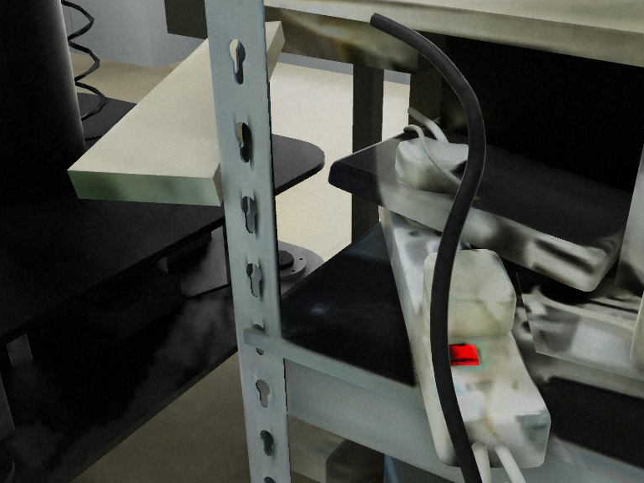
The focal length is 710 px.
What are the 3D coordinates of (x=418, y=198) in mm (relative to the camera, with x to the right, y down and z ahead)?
(60, -27, 436)

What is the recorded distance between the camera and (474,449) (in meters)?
0.295

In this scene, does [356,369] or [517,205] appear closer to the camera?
[356,369]

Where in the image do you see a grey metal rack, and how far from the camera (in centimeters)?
(348,333), 39.9 centimeters

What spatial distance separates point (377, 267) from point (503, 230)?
9.1 centimetres

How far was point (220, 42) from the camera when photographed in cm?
33.5

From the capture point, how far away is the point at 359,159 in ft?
1.555

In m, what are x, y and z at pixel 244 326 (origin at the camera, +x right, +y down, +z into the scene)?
(-0.043, 0.048, 0.408)

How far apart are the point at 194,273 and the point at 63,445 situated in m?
0.353

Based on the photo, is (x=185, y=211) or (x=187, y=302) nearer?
(x=185, y=211)

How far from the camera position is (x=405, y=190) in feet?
1.444

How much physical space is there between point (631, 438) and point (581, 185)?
9.25 inches

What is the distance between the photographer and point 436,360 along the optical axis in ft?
0.883

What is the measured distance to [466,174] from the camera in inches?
10.90

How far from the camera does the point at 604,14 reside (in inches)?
17.93

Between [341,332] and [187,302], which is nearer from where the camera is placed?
[341,332]

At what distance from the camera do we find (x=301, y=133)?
233.4 cm

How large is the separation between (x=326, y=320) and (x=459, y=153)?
13.8 centimetres
